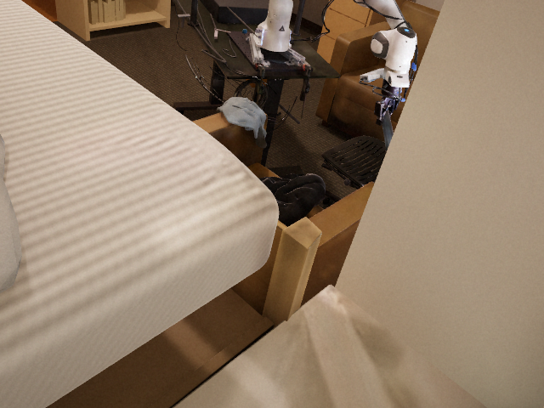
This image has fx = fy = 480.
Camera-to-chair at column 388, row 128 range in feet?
6.0ft
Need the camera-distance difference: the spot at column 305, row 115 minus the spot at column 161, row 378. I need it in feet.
8.4ft
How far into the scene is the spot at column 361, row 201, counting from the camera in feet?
5.5ft
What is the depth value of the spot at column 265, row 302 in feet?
3.8ft
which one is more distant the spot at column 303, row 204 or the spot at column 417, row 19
the spot at column 417, row 19
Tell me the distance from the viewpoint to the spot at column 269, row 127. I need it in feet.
8.2ft
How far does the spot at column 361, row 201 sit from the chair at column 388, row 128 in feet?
1.1ft
